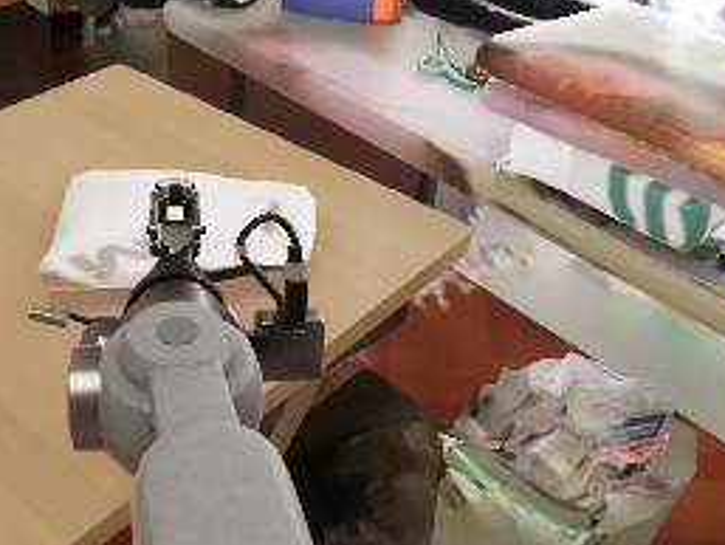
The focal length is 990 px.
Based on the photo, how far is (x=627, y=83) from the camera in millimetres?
844

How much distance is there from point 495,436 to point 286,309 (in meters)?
0.486

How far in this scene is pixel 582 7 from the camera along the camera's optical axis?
1133 millimetres

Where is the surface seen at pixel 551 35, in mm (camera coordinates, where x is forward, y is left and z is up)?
(911, -166, 211)

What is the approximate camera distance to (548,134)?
0.870 metres

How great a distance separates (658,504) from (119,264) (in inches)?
22.50

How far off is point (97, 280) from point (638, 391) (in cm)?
62.1

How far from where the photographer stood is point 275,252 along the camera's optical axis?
84.5 centimetres

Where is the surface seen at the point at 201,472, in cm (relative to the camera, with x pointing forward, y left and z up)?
(43.4, 7.1, -8.9)

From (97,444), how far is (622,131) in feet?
1.666

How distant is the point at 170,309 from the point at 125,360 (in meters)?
0.040

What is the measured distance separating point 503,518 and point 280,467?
21.92 inches

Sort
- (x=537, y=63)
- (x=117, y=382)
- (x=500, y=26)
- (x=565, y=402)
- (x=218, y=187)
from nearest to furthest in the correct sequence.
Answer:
(x=117, y=382) < (x=537, y=63) < (x=218, y=187) < (x=565, y=402) < (x=500, y=26)

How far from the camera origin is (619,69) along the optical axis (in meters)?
0.860

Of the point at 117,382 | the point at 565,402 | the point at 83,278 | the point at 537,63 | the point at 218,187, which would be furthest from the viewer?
the point at 565,402

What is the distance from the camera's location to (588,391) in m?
1.120

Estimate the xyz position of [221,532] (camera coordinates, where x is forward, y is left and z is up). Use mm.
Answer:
(409, 59, -109)

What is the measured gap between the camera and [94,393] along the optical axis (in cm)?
50.4

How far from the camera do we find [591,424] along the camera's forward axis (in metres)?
1.083

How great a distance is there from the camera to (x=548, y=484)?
3.264 ft

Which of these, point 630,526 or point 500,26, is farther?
point 500,26

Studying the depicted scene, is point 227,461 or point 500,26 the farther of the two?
point 500,26
